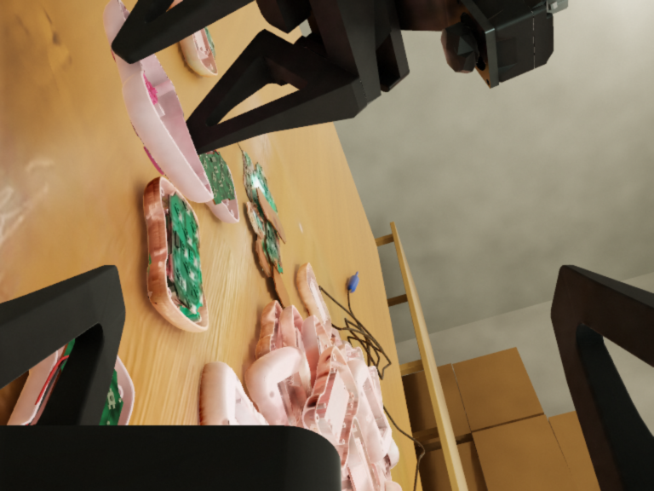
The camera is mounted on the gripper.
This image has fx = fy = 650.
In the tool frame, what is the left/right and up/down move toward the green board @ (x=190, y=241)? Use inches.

Left by 3.4 inches and down by 4.5 inches

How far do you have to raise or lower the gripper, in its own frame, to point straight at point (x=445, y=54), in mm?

Up by 26 millimeters

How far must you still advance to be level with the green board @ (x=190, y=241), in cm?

21.8 centimeters

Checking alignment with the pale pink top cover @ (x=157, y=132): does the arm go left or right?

Left

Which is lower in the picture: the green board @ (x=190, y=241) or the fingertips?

The fingertips

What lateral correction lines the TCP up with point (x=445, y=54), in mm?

Right by 39 millimeters

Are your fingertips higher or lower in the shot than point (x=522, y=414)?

Higher

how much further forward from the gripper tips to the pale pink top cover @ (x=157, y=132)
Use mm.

84 millimeters

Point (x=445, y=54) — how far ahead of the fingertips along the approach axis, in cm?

10.8 centimeters

